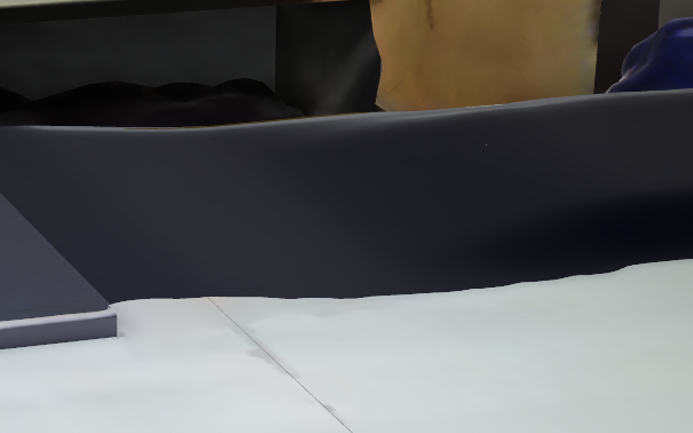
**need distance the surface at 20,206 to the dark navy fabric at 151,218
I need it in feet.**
~0.5 ft

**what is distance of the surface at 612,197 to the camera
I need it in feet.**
~13.8 ft

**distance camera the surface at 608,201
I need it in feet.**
~13.8 ft

